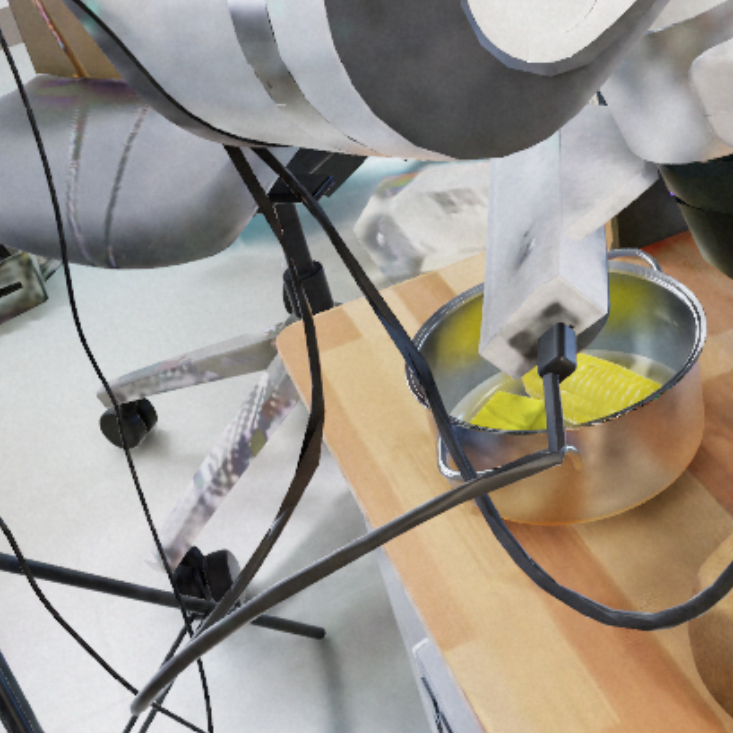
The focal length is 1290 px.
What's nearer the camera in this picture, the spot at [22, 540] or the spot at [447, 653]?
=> The spot at [447, 653]
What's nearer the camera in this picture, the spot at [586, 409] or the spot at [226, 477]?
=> The spot at [586, 409]
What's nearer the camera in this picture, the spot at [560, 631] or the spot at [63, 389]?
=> The spot at [560, 631]
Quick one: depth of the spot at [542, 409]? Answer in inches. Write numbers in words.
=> Twenty-three inches
